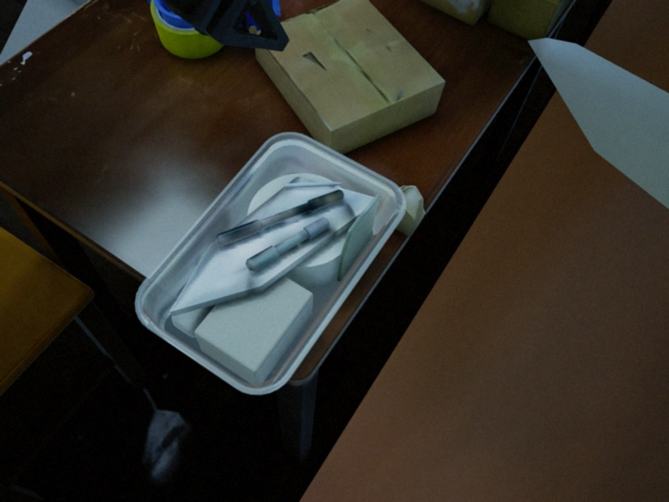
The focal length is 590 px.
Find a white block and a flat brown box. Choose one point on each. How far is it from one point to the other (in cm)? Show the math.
White block: at (277, 316), depth ≈ 55.0 cm
Flat brown box: at (375, 73), depth ≈ 70.6 cm
Gap in the image plane ≈ 29.0 cm
Depth gap = 70.6 - 55.0 = 15.6 cm
Distance = sqrt(gap in the image plane^2 + depth gap^2) = sqrt(29.0^2 + 15.6^2) = 32.9 cm
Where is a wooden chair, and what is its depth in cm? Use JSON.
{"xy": [27, 304], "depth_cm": 91.6}
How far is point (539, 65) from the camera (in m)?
1.270
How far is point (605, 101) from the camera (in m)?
0.792
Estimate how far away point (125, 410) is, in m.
1.295
